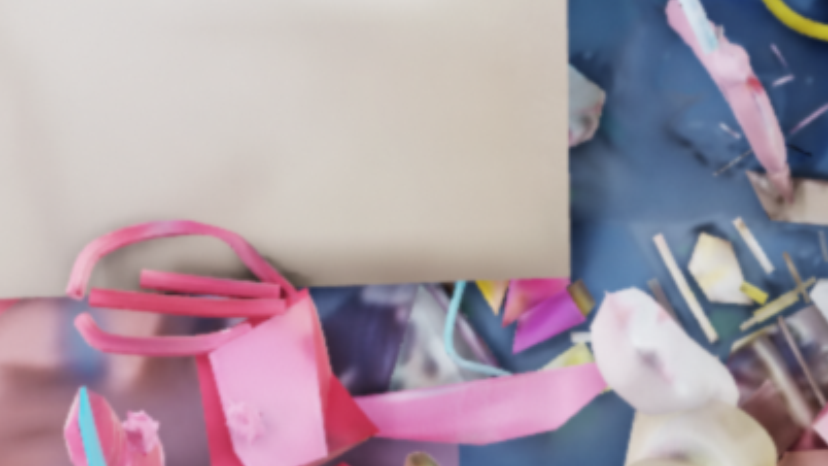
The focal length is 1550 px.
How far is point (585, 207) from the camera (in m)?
1.000
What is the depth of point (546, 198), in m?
0.959
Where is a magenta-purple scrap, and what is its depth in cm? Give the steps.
Position in the image: (559, 308)
Opposite edges: (515, 333), (574, 304)
Apparent size = √((574 − 515)² + (333 − 304)²) = 66 px
Actual size ≈ 4.2 cm
Distance = focal length × actual size / apparent size = 1550 × 4.2 / 66 = 98.6 cm
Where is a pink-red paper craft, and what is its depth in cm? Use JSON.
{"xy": [274, 419], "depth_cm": 87.0}
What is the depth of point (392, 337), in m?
0.966
